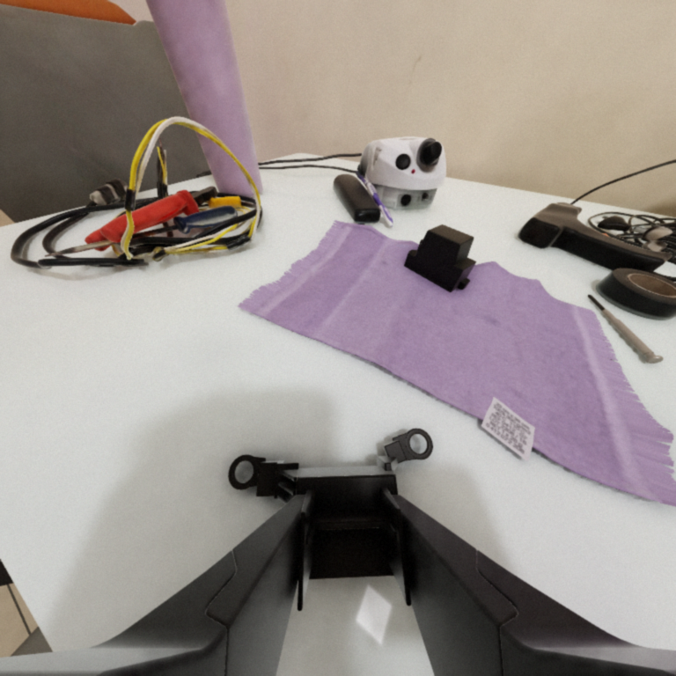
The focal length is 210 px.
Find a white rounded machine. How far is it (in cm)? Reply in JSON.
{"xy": [394, 176], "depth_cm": 32.8}
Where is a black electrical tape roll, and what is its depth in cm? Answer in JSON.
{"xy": [647, 293], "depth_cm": 20.4}
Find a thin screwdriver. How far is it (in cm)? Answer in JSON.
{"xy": [640, 348], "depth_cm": 17.8}
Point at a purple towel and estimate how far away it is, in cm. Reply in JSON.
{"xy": [509, 342], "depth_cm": 18.0}
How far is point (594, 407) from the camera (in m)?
0.14
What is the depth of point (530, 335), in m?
0.19
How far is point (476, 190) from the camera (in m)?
0.47
